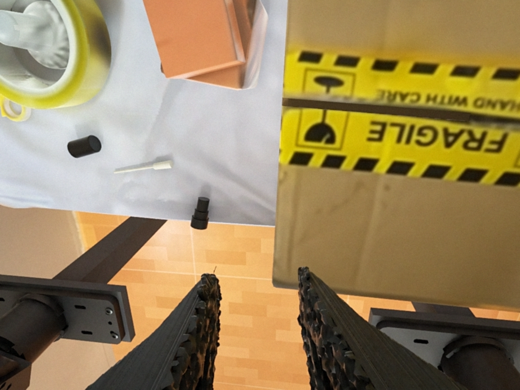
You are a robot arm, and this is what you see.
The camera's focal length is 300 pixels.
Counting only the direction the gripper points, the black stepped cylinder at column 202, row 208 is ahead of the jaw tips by 19.0 cm.
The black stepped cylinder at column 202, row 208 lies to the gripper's left.
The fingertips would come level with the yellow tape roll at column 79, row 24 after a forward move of 20.2 cm.
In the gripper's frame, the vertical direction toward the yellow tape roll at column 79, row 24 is up.
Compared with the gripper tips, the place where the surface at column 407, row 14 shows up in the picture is higher.
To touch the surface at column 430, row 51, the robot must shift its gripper 8.1 cm right, 7.0 cm up and 7.2 cm forward.
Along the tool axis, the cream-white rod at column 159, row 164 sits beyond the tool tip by 20.8 cm.
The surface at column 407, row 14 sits 13.3 cm from the gripper's fingertips.
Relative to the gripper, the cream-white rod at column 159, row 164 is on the left.
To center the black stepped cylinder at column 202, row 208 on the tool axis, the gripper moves 5.0 cm left and 7.7 cm down.
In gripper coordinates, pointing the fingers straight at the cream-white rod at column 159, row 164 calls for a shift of 9.2 cm left and 3.5 cm down.
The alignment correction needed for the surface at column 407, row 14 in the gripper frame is 6.9 cm right and 8.5 cm up.
